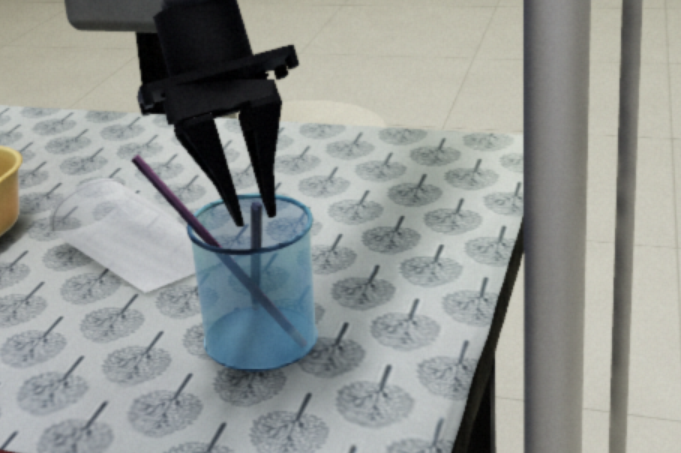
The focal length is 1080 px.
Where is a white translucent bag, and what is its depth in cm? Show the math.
Pixel: (87, 225)
Opposite edges: (65, 193), (190, 274)
Size in the image = sqrt((190 - 65)^2 + (274 - 193)^2) = 149 px
Real size ≈ 12.7 cm
Distance = focal length * real size / size in the image = 1080 * 12.7 / 149 = 92.1 cm
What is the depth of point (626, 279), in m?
1.321
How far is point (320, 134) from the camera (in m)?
1.160
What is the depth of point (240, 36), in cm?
69.4
